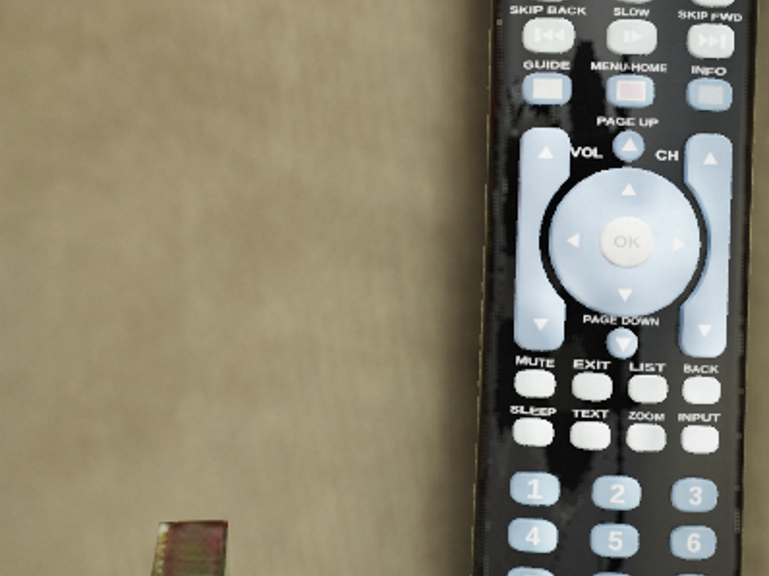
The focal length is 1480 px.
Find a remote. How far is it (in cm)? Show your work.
Pixel: (632, 507)
Opposite edges: (487, 164), (753, 172)
Size in the image = √((753 − 487)² + (172 − 164)²) = 266 px
Physical size ≈ 4.7 cm
Distance from the camera = focal length × physical size ÷ size in the image = 1480 × 4.7 ÷ 266 = 26.2 cm
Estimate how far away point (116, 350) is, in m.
0.28
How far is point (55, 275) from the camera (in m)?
0.28
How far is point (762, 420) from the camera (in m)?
0.28
